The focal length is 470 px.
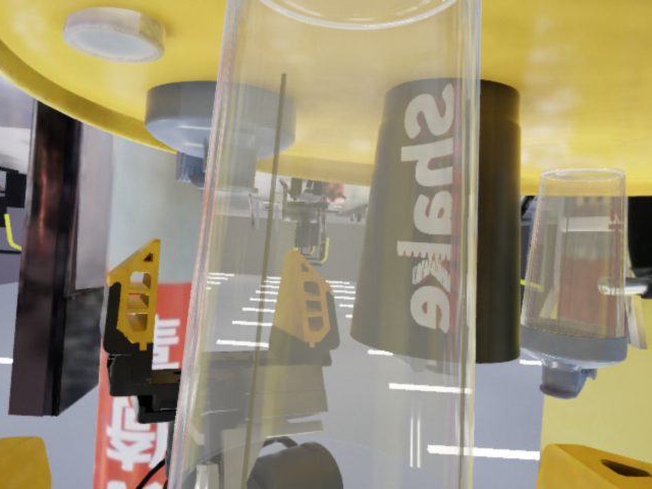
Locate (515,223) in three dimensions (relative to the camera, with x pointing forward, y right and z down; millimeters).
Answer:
(231, 91, -10)

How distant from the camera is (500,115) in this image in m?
0.23

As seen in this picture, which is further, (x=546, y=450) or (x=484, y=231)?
(x=484, y=231)

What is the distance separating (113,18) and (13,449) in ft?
0.47

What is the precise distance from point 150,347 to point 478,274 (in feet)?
0.57

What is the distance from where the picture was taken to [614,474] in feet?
0.25

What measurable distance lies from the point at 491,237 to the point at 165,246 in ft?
1.20

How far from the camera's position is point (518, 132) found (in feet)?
0.77

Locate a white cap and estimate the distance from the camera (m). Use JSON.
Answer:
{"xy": [125, 31], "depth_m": 0.164}

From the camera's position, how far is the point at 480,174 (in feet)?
0.72

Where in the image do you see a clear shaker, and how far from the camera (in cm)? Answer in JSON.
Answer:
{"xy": [589, 272], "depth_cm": 42.2}

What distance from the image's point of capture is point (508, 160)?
0.744 ft

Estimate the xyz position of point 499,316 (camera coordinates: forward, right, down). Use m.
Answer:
(0.221, 0.080, 0.033)

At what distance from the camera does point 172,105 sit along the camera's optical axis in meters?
0.25

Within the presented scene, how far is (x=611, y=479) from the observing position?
0.244 feet

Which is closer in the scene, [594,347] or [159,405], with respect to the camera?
[159,405]

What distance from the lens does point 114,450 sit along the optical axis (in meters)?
0.49

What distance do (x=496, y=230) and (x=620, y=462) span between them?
150 millimetres

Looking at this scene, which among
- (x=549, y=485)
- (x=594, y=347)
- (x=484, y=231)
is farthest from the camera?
(x=594, y=347)
